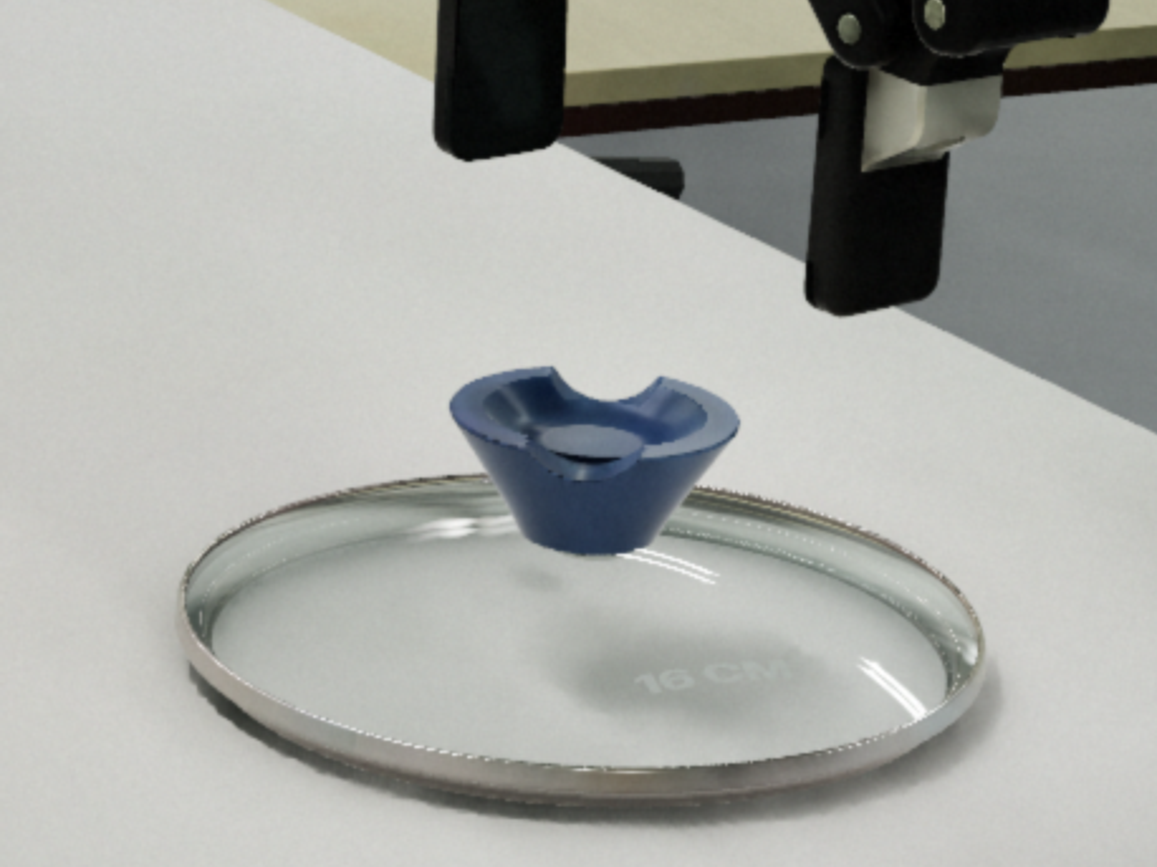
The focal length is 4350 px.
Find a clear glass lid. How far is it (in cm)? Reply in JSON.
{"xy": [653, 660], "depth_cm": 88.1}
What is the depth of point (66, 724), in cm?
87.6
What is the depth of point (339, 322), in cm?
113.5
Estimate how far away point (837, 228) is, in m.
0.63
